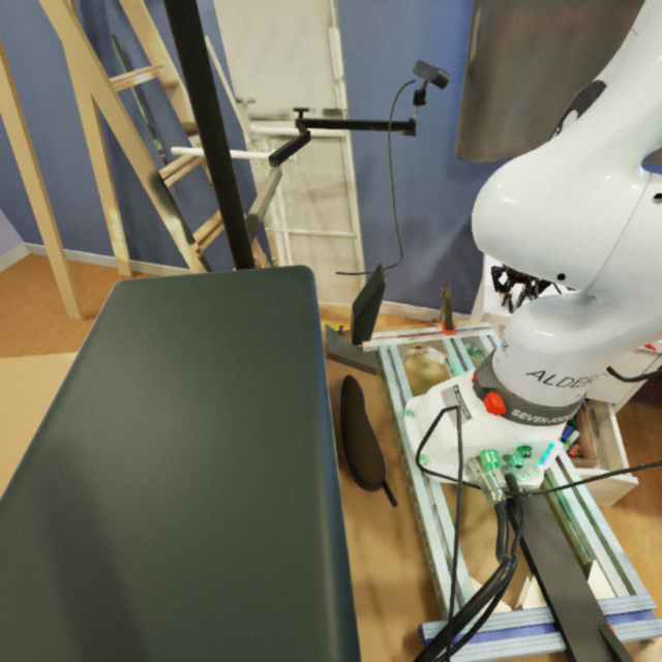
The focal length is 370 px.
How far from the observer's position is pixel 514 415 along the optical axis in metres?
0.451

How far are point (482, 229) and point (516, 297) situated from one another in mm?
663

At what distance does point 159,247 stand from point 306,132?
5.105 feet

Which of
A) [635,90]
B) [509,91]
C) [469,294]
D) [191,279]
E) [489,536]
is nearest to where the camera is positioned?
[635,90]

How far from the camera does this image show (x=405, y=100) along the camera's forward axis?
1296 millimetres

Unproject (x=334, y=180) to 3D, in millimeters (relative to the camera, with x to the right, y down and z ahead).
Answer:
(13, -547, 1331)

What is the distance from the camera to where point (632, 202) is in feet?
0.943

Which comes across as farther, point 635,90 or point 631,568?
point 631,568

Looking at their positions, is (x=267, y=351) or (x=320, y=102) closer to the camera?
(x=267, y=351)

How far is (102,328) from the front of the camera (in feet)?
1.746

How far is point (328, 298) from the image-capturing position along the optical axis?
1.734 metres

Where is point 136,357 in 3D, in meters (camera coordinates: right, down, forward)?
(-0.261, 0.035, 0.489)

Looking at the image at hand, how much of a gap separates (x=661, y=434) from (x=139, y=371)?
1853mm

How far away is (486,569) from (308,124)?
100.9 cm

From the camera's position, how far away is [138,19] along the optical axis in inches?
51.18

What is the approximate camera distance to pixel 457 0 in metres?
1.083

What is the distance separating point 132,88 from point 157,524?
1.805 metres

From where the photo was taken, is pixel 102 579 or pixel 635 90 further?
pixel 102 579

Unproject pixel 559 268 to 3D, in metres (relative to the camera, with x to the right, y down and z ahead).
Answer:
(0.206, -0.056, 0.331)

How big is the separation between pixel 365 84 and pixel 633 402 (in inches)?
65.53

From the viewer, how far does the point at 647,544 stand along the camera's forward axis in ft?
3.846

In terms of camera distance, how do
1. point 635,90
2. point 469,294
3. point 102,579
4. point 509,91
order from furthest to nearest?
point 469,294, point 509,91, point 102,579, point 635,90

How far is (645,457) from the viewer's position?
1373 mm
